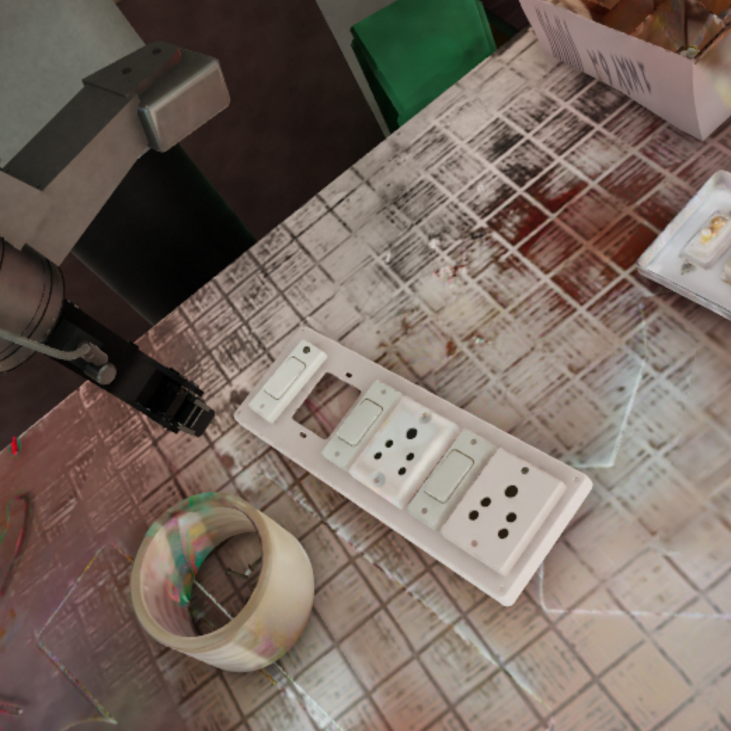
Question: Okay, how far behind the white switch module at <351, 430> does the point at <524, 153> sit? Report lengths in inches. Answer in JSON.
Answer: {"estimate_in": 3.4}

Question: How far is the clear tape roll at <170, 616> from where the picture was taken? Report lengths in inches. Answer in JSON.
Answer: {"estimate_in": 20.6}

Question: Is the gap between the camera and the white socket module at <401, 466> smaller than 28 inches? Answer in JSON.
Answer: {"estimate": true}

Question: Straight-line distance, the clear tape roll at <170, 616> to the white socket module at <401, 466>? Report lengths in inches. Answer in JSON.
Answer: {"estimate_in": 6.3}

